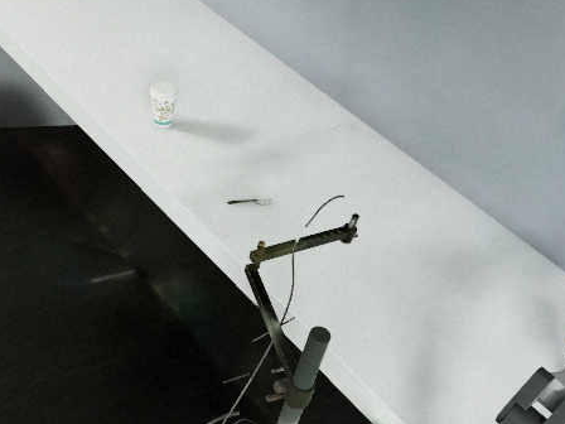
straight-line distance the point at (95, 47) to the paper cup at (162, 110): 0.5 m.
nearest pick (the paper cup at (162, 110), the point at (361, 331)): The point at (361, 331).
farther object (the point at (95, 47) | the point at (520, 377)): The point at (95, 47).
nearest pick (the point at (322, 401), the point at (390, 188)): The point at (390, 188).
depth to the point at (429, 34): 2.1 m.
the point at (310, 159) observed depth: 2.2 m.
